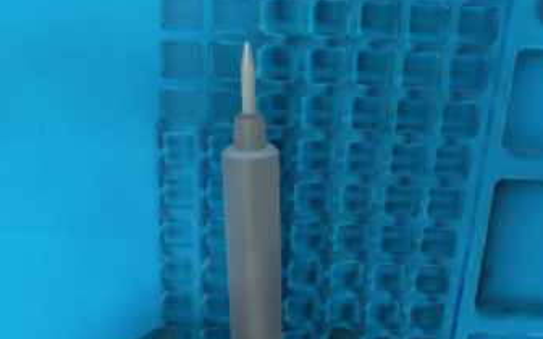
Checking: how far is the point at [60, 242] from my camera right now?
Answer:
Maybe 97 millimetres.
distance camera the point at [55, 29]
Answer:
84 millimetres from the camera.
I want to know how far the slim grey screwdriver @ [260, 178] is from the point at [445, 312].
Answer:
Around 50 millimetres, point to point.
If you measured straight from the point at [60, 242] to the point at [345, 188] with a ruler, what would you get?
Answer:
About 57 millimetres apart.
Distance of the point at [55, 29] relative to the point at [46, 123]?
Answer:
It comes to 17 millimetres.
depth from camera for the slim grey screwdriver @ [260, 178]
Answer:
Somewhere near 80 millimetres.
does the camera sit more than 100 millimetres from the point at [222, 52]
True or false?
Answer:
false
